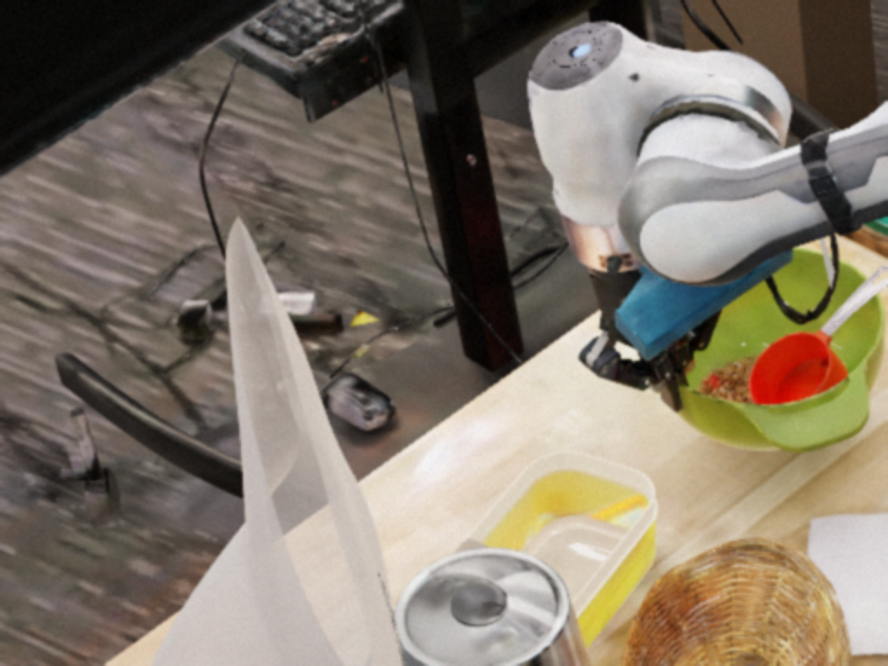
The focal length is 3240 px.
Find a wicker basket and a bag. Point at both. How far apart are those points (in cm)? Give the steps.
Wicker basket: pixel (826, 625), depth ≈ 235.4 cm
Bag: pixel (328, 568), depth ≈ 236.3 cm
Difference across the image ≈ 36.4 cm
Depth difference = 236.3 − 235.4 = 0.9 cm
Straight-line distance = √(difference across the image² + depth difference²) = √(36.4² + 0.9²) = 36.4 cm
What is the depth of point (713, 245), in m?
2.19
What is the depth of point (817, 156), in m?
2.14
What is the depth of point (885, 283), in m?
2.53
